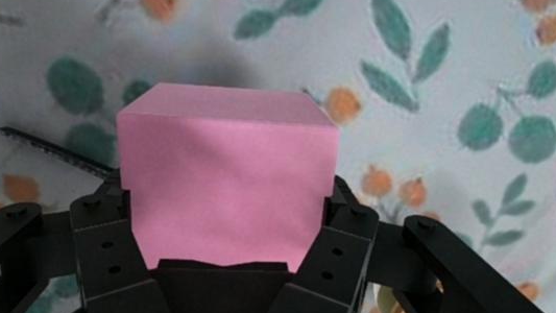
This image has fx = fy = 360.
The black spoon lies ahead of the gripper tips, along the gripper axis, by three inches.
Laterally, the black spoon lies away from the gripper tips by five inches to the left.
